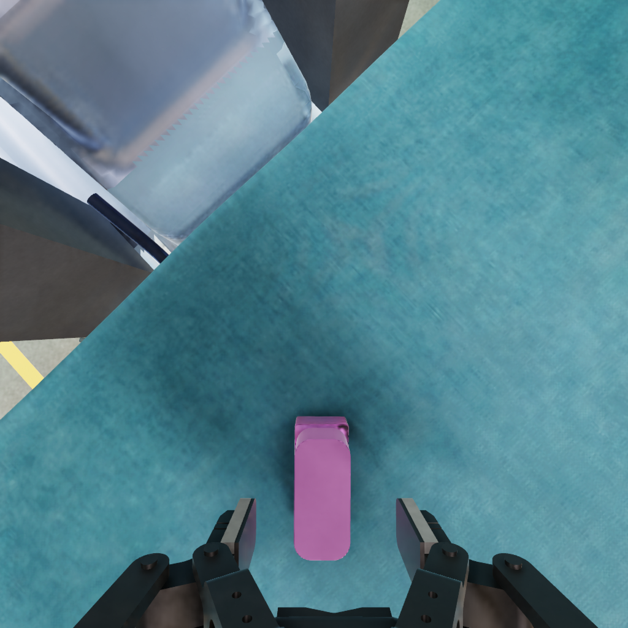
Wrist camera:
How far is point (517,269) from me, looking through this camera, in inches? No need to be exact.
About 9 inches
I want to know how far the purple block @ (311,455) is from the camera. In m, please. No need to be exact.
About 0.18 meters
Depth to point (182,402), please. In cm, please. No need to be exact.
About 22 centimeters
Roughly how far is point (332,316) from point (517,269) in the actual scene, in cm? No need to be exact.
About 12 centimeters
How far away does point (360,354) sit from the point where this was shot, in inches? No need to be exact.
About 9 inches
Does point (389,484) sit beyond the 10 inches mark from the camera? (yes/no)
No
